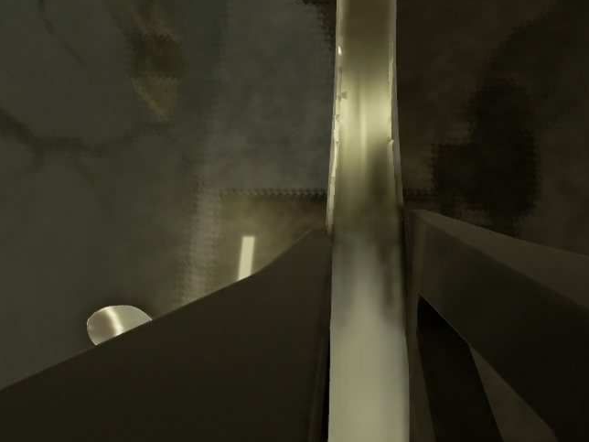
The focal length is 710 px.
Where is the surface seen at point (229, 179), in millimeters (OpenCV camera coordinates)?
(-33, -21, 357)

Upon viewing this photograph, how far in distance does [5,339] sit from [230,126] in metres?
0.153

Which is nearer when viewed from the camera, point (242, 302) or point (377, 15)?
point (242, 302)

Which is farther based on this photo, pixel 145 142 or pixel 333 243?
pixel 145 142

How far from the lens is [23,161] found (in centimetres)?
39.2

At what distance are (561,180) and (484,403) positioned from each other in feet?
0.832

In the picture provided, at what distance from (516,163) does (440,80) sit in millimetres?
58

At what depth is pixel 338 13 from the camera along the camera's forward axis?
84 millimetres

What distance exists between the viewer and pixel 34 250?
0.369m

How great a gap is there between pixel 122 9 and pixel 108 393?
0.411 metres

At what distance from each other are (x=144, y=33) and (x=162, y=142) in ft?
0.241

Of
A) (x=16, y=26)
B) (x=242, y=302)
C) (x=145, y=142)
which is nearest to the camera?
(x=242, y=302)

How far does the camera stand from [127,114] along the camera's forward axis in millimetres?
387

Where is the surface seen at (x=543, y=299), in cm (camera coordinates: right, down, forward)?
(1.7, 0.5, 4.9)

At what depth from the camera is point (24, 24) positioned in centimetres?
43.0

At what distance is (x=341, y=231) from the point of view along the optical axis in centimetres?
9.6

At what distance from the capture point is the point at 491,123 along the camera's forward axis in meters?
0.335

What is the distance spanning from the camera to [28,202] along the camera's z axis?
1.249ft

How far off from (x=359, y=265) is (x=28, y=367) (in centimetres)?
29.0

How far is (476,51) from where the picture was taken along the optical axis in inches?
13.82

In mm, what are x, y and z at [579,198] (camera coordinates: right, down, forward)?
(126, -10, 312)

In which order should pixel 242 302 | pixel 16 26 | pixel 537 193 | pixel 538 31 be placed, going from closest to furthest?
pixel 242 302
pixel 537 193
pixel 538 31
pixel 16 26

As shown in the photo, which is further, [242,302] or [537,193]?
[537,193]
